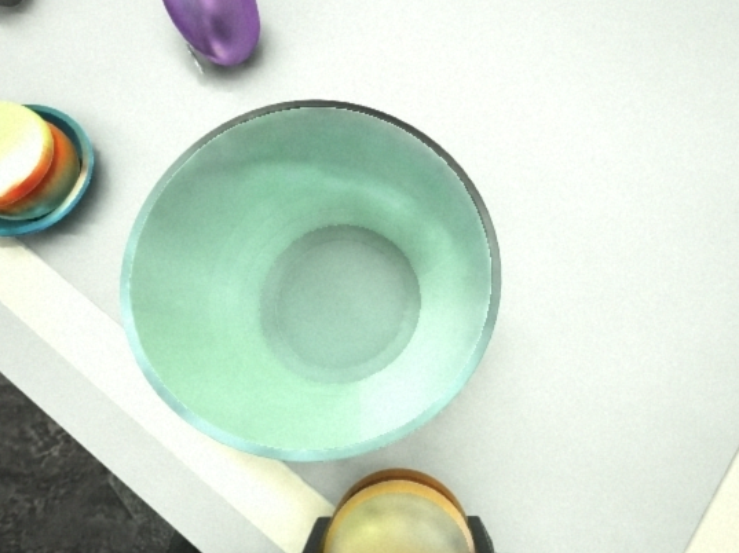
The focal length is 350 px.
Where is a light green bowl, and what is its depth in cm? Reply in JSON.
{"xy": [366, 293], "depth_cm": 23.1}
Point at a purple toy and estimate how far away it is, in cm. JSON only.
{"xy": [215, 17], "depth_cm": 22.8}
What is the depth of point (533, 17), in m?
0.275
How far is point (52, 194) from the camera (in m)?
0.229
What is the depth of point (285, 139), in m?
0.180
